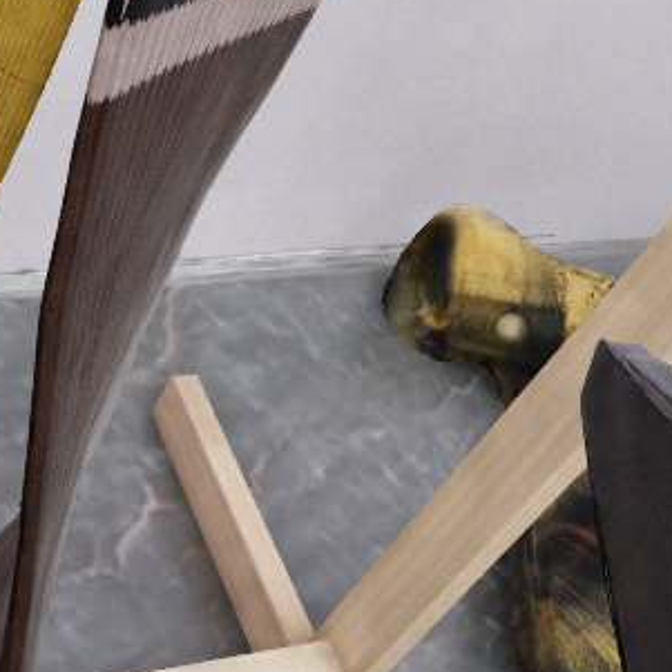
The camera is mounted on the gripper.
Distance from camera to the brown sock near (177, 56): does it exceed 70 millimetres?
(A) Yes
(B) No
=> A
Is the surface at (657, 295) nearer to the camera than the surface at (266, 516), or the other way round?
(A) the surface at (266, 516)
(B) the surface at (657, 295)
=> B
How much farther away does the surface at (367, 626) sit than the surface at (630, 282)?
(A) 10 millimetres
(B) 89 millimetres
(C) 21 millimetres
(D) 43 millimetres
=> B
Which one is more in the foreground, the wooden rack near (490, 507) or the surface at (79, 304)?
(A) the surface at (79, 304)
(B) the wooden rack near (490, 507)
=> A
